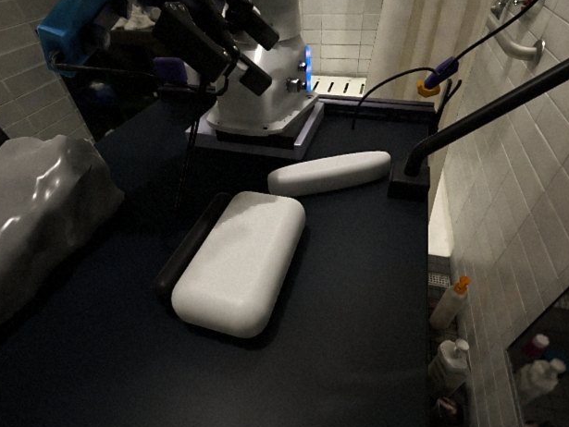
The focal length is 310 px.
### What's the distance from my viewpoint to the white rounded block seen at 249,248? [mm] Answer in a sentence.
In this image, the depth of the white rounded block seen at 249,248 is roughly 305 mm.

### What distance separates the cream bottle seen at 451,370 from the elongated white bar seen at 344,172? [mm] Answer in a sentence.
From the cream bottle seen at 451,370 to the elongated white bar seen at 344,172 it is 791 mm.

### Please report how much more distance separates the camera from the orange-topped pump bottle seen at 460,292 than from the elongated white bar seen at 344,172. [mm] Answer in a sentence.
Behind the elongated white bar seen at 344,172, at a greater camera distance, sits the orange-topped pump bottle seen at 460,292, by 626 mm.

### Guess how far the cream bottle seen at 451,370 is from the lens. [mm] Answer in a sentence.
In this image, the depth of the cream bottle seen at 451,370 is roughly 875 mm.

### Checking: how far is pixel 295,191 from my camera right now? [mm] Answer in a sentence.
Along the camera's viewing axis, pixel 295,191 is 430 mm out.

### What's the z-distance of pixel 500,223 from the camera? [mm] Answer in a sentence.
The estimated depth of pixel 500,223 from the camera is 1025 mm.

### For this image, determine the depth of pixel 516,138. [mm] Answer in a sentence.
Pixel 516,138 appears at a camera distance of 1018 mm.

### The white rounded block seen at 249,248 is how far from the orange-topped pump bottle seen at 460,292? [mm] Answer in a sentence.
The estimated distance from the white rounded block seen at 249,248 to the orange-topped pump bottle seen at 460,292 is 1013 mm.

